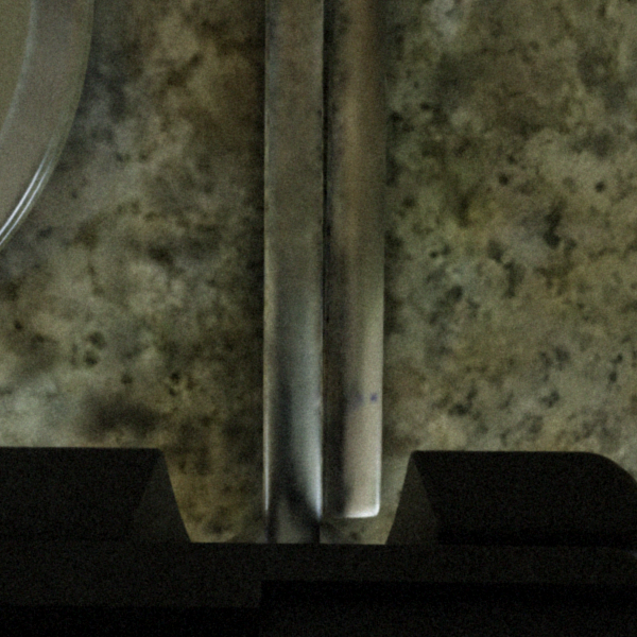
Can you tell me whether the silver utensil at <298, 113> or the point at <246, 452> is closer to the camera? The silver utensil at <298, 113>.
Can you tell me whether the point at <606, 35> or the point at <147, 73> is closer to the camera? The point at <147, 73>.
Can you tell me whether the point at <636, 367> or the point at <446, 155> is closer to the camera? The point at <446, 155>.
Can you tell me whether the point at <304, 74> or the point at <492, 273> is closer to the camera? The point at <304, 74>.
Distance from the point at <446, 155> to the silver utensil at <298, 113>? 47 mm.
